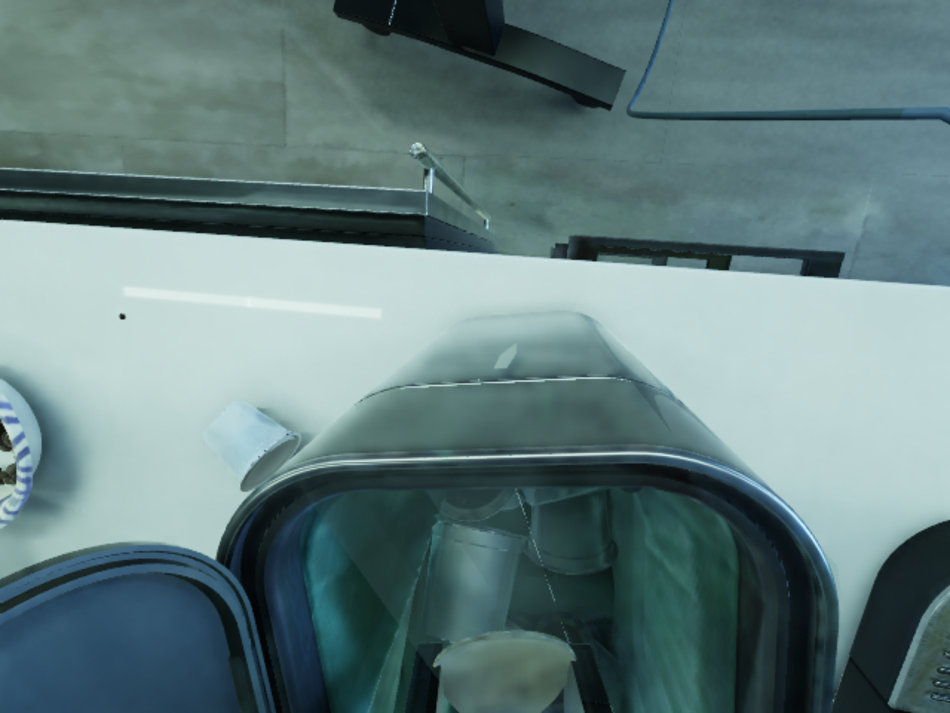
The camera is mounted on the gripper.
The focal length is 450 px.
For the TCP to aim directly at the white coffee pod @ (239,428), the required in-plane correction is 16 cm left and 2 cm up.
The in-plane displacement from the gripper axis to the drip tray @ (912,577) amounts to 26 cm right and 7 cm down.
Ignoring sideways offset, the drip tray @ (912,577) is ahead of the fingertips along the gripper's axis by 14 cm.
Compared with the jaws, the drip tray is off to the right.
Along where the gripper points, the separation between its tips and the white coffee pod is 17 cm.
